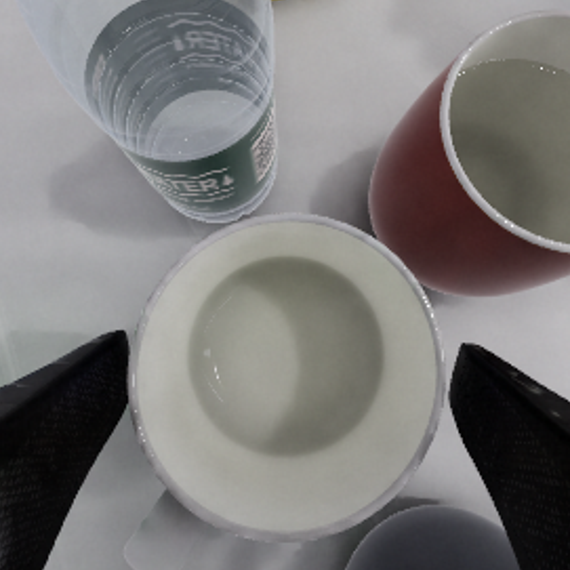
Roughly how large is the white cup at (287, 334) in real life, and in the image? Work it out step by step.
True size: about 8.2 cm
Opposite edges: (283, 542), (290, 212)
Size in pixels = sqrt((290 - 283)^2 + (542 - 212)^2) = 330 px
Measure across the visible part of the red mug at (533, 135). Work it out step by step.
True size: about 8.3 cm
Opposite edges: (509, 17), (563, 277)
Size in pixels = sqrt((563 - 509)^2 + (277 - 17)^2) = 266 px
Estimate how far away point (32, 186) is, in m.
0.202
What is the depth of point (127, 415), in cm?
18.3
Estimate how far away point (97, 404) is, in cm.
10.3
